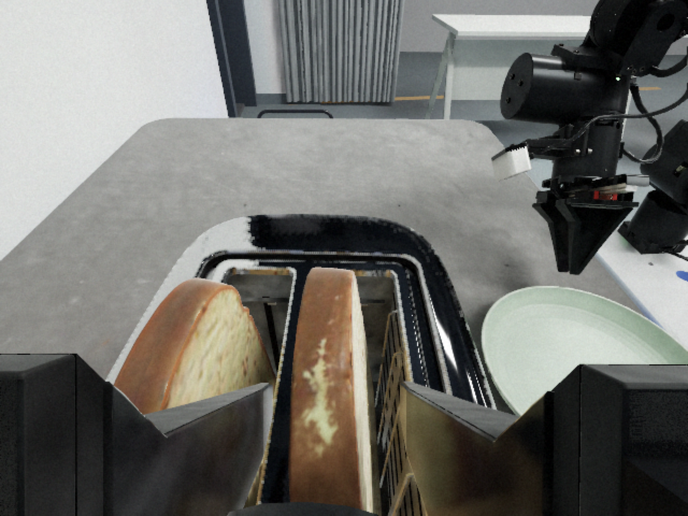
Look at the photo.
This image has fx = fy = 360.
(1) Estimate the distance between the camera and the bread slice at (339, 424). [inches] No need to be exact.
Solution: 4 in
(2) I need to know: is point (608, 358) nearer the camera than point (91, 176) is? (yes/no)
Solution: Yes
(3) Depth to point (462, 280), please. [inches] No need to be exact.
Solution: 18 in
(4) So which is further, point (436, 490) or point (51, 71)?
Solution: Point (51, 71)
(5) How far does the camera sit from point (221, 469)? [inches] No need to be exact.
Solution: 3 in
